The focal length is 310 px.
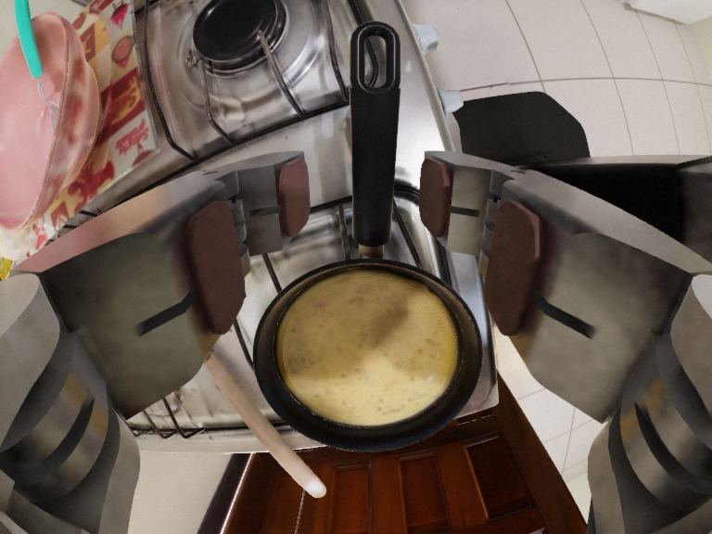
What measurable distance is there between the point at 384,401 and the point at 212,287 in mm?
168

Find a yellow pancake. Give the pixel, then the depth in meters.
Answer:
[368,346], 0.185 meters

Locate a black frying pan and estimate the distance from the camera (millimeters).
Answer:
(380, 126), 108 millimeters

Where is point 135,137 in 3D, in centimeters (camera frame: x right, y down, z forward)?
(-15.4, -9.0, 16.3)

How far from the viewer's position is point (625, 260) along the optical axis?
0.119ft

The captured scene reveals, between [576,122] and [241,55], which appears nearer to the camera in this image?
[241,55]

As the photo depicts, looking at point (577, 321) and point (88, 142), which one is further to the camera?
point (88, 142)

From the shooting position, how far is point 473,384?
171 mm

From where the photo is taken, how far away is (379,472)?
25.02 inches

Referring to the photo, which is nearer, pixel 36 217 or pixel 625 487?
pixel 625 487

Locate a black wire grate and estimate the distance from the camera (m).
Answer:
(204,429), 0.269 m

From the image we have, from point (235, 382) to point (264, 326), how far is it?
0.388 feet

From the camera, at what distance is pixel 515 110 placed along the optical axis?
0.647 meters

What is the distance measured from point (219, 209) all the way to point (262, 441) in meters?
0.254

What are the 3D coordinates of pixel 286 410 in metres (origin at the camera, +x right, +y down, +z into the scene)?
(-0.046, 0.096, 0.188)

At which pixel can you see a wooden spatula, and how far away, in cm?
(259, 421), 24.4 cm

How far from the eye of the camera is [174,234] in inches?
2.01

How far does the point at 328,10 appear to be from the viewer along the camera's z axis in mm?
145

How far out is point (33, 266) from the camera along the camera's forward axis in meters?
0.032

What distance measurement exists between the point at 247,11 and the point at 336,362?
25.3cm

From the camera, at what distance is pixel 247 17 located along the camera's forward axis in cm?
15.7
